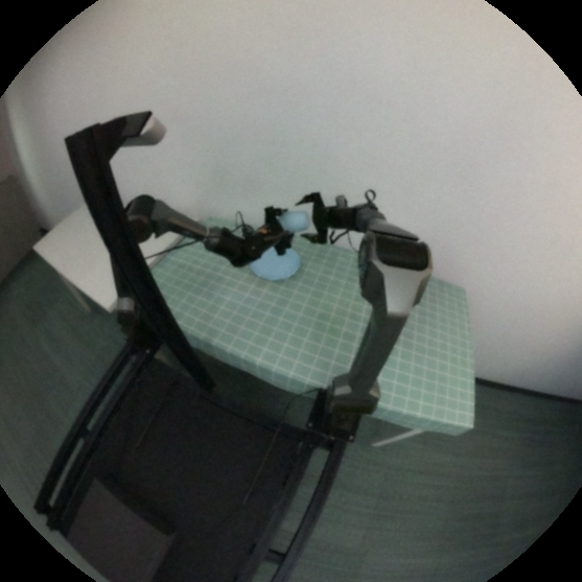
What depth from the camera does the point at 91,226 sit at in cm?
106.2

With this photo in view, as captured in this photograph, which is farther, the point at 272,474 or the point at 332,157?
the point at 332,157

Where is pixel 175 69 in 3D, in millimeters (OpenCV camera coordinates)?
(-452, -862, 574)

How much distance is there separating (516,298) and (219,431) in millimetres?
1275

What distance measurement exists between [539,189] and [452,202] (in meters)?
0.36

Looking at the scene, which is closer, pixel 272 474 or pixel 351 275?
pixel 272 474

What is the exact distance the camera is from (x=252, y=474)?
0.45 meters

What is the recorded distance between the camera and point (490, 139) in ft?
1.46

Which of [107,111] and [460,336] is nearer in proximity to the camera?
[460,336]

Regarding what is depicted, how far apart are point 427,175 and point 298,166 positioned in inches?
17.62

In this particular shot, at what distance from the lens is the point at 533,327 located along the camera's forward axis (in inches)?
31.53

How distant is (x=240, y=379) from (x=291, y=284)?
0.80m

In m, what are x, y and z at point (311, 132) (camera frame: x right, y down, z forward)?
(0.068, -0.521, 0.670)

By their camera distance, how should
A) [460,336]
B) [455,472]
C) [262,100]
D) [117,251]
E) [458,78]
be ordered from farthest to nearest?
[455,472] → [460,336] → [262,100] → [458,78] → [117,251]

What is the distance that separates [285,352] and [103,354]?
150.7 centimetres

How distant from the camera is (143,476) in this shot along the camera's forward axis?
39.8 cm

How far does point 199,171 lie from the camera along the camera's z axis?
921 millimetres

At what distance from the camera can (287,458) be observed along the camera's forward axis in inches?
18.91

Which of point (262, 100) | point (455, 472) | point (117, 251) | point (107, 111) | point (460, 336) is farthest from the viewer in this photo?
point (455, 472)

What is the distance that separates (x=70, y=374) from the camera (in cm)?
116.2

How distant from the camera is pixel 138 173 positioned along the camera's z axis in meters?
1.03

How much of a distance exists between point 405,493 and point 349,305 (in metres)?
1.14

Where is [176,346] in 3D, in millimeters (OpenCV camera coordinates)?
(-201, 97, 381)
